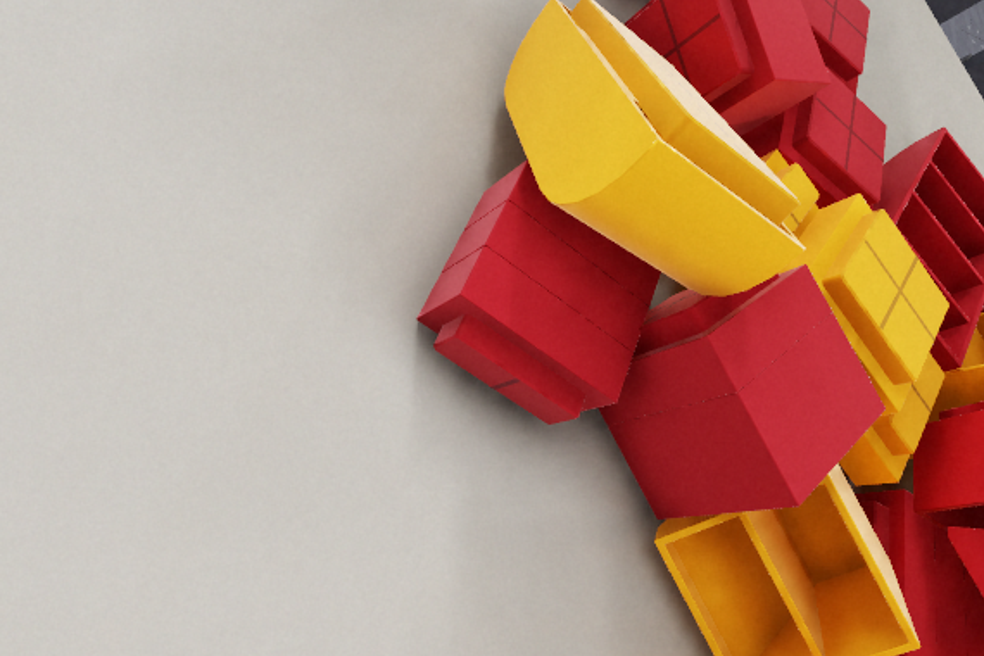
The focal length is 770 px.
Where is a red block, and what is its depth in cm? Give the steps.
Location: (694, 422)
Endpoints: (626, 460), (847, 339)
Size in pixels = sqrt((847 - 626)^2 + (460 - 339)^2) = 252 px
Actual size: about 4.4 cm
Distance from the camera = focal length * actual size / size in pixels = 770 * 4.4 / 252 = 13.4 cm
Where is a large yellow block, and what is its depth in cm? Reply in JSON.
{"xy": [694, 218], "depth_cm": 10.6}
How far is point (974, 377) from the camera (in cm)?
16.5
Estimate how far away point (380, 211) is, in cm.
12.9
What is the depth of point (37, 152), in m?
0.103
